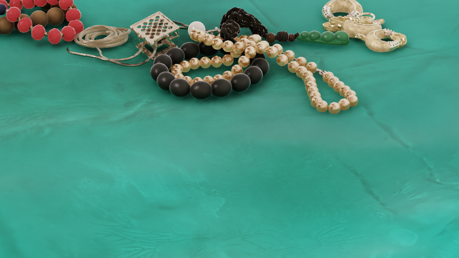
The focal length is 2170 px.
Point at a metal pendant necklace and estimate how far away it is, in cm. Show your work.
Pixel: (170, 31)
Opposite edges: (135, 46), (176, 25)
Apparent size = √((176 − 135)² + (46 − 25)²) = 46 px
Actual size ≈ 2.9 cm
Distance from the camera = focal length × actual size / apparent size = 2170 × 2.9 / 46 = 136.8 cm
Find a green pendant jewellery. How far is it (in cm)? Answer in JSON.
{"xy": [237, 20], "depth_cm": 139.8}
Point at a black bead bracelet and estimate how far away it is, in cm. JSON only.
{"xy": [262, 69], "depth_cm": 134.6}
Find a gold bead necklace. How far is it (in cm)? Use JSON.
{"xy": [251, 45], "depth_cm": 135.8}
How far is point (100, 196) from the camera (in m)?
1.198
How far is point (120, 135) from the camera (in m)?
1.276
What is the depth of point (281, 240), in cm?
115.4
